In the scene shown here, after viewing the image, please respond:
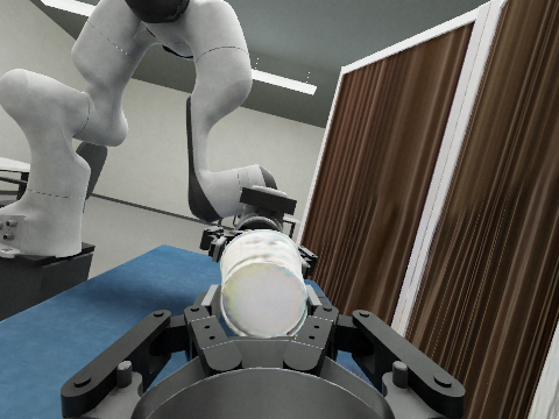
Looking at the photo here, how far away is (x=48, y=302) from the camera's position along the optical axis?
37.1 cm

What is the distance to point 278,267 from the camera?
161mm

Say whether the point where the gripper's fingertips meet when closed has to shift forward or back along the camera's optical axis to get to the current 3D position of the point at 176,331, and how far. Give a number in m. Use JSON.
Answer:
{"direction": "back", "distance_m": 0.055}

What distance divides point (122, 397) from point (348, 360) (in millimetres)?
485

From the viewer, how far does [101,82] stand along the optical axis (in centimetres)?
48.6

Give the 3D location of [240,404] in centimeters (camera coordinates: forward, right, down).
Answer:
(4.5, -0.8, 3.7)

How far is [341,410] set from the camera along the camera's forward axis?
0.159ft

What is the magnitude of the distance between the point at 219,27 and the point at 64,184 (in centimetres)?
47.4

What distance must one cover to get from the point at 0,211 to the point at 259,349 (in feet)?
2.395

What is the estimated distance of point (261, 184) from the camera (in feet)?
1.509

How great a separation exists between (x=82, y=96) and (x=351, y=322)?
697 millimetres

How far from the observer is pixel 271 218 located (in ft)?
1.356

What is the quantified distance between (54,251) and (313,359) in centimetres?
67.7

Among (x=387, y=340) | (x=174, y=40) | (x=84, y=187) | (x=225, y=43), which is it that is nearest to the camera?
(x=387, y=340)

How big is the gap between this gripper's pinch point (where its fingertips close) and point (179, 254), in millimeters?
715

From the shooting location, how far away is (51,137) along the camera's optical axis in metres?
0.467

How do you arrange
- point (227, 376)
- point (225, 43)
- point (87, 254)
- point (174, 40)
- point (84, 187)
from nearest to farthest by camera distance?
point (227, 376) < point (225, 43) < point (174, 40) < point (84, 187) < point (87, 254)

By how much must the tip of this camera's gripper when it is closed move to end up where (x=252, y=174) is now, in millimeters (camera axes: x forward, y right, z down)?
(285, -43, -135)

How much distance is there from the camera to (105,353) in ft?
0.302

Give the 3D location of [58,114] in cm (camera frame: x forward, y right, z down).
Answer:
(46.2, -46.6, -19.8)

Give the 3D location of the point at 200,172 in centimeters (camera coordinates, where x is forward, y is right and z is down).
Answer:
(46.0, -16.0, -7.2)

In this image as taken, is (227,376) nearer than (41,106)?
Yes

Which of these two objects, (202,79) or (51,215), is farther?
(51,215)

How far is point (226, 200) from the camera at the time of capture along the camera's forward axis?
17.90 inches

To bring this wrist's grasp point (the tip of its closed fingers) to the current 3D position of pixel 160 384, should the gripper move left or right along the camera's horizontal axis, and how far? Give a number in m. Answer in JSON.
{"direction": "left", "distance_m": 0.026}

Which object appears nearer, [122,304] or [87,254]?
[122,304]
